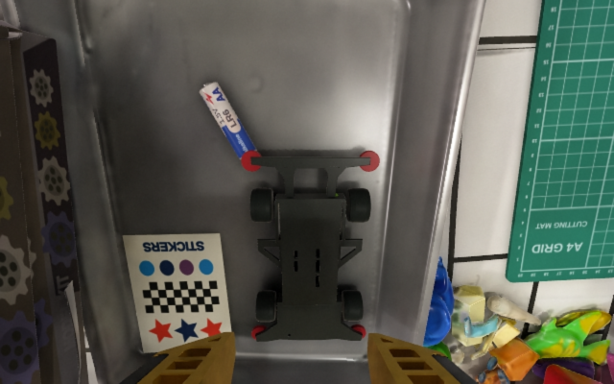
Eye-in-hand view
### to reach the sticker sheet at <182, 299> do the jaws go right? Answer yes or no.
No.

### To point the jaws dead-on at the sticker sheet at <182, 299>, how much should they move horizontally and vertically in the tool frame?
In the tool frame, pointing the fingers straight at the sticker sheet at <182, 299> calls for a shift of 93 millimetres to the left and 26 millimetres down.

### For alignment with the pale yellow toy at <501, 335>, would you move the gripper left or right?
Horizontally, the pale yellow toy at <501, 335> is offset from the gripper to the right.

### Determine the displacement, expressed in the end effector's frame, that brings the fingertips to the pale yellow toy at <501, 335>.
Measured from the fingertips in the tool frame, the pale yellow toy at <501, 335> lies 157 millimetres to the right, 59 millimetres down and 81 millimetres forward.

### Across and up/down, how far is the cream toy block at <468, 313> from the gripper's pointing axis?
The in-plane displacement from the gripper axis to the cream toy block at <468, 313> amounts to 126 millimetres to the right and 36 millimetres down.

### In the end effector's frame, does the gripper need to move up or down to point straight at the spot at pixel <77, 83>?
In the gripper frame, the vertical direction toward the spot at pixel <77, 83> is up.

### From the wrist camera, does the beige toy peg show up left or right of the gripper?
To center on the beige toy peg, the arm must translate right.

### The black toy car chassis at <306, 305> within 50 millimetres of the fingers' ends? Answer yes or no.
No.

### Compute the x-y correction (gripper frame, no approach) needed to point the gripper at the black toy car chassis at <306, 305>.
The alignment correction needed for the black toy car chassis at <306, 305> in the gripper frame is 2 millimetres to the right and 23 millimetres down.

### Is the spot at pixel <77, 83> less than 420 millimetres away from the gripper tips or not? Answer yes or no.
Yes.

